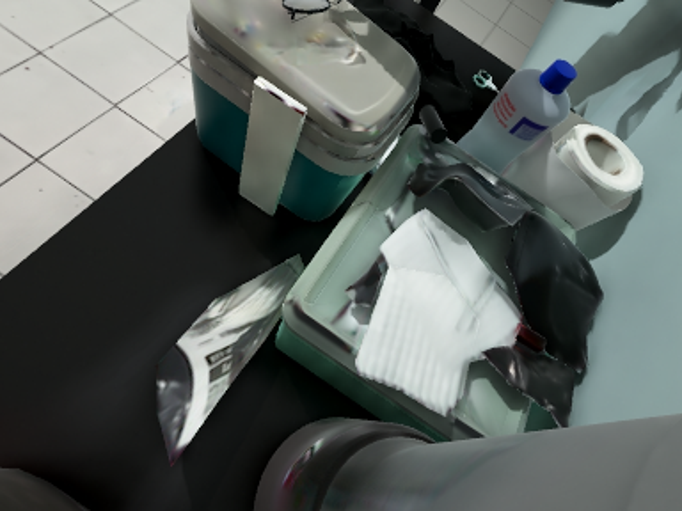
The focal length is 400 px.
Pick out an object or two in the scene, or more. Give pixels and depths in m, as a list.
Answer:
- white paper towel roll (574, 176): 0.477 m
- white folded sheet (469, 318): 0.399 m
- translucent plastic bottle (505, 139): 0.518 m
- teal cooler (327, 171): 0.447 m
- packet (237, 323): 0.440 m
- crumpled black plastic bag (540, 275): 0.434 m

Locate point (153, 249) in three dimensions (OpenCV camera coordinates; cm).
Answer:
(-22.9, -0.7, 48.2)

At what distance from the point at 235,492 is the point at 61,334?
24.6 cm

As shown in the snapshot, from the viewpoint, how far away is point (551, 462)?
12.7 cm

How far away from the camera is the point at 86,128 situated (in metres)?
1.275

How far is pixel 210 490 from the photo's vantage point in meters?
0.400

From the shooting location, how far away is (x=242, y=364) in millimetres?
415

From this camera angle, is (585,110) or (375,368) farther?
(585,110)

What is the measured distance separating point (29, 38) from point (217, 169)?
1.354 metres

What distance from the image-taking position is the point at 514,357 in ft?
1.293

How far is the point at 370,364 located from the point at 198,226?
0.988 feet

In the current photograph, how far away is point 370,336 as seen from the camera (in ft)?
1.155

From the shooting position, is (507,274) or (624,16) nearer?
(507,274)

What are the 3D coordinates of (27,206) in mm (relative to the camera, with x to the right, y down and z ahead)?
(-898, -139, 1122)

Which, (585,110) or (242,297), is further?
(585,110)

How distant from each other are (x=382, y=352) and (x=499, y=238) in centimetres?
22.4

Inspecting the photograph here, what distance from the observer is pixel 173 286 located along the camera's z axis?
47.1cm

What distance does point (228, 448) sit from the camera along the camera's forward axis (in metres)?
0.420
